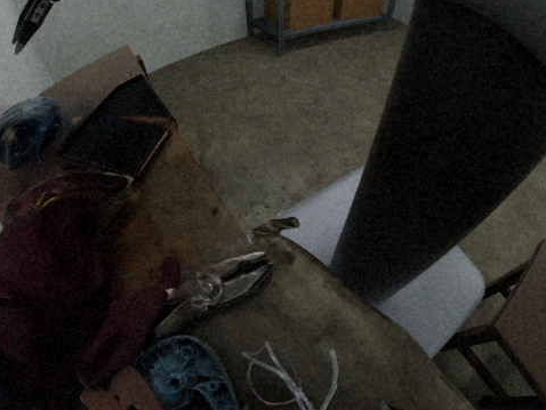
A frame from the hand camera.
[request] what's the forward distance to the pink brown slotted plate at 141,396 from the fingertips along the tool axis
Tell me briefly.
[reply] 1.8 inches or so.
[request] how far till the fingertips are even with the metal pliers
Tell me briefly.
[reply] About 4.1 inches, forward only.
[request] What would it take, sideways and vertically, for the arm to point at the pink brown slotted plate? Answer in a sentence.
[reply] Go 5.8 inches left and 1.6 inches down.
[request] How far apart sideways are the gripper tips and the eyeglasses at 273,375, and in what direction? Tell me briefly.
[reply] Estimate: 1.3 inches left.
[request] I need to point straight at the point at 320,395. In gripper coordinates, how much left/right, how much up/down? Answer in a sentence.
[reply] You'd move 0.4 inches right and 1.8 inches down.
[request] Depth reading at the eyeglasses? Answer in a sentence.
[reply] Its depth is about 8.9 inches.
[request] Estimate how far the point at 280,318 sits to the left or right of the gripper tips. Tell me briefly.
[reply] 1.1 inches left, more or less.
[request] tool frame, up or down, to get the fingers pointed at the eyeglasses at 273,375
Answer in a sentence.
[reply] Move down.
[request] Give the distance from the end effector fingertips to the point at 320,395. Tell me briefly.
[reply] 3.8 inches away.
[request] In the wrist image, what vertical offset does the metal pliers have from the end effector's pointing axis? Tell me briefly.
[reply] Around 2.1 inches up, I think.
